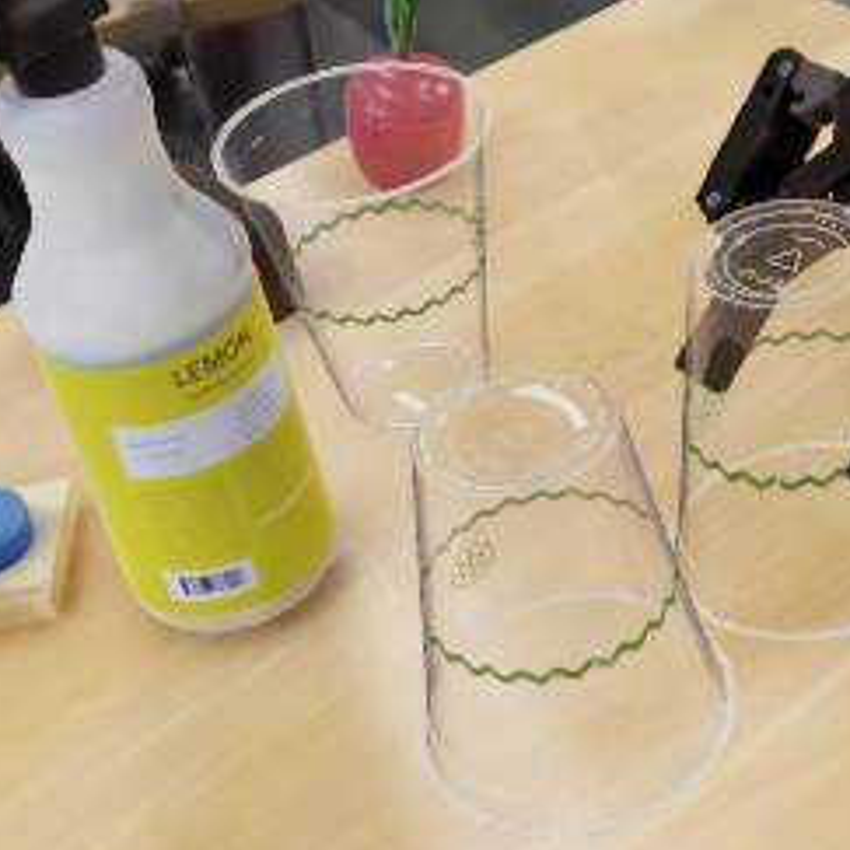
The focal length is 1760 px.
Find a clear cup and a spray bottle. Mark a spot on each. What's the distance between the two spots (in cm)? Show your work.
Clear cup: pixel (788, 372), depth ≈ 48.0 cm
Spray bottle: pixel (211, 411), depth ≈ 50.9 cm
Gap across the image ≈ 16.5 cm
Depth gap = 50.9 − 48.0 = 2.9 cm
Distance = √(gap across the image² + depth gap²) = √(16.5² + 2.9²) = 16.8 cm
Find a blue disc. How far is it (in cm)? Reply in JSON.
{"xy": [1, 529], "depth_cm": 58.2}
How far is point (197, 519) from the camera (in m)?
0.527
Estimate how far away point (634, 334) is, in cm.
66.2
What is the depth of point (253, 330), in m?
0.514
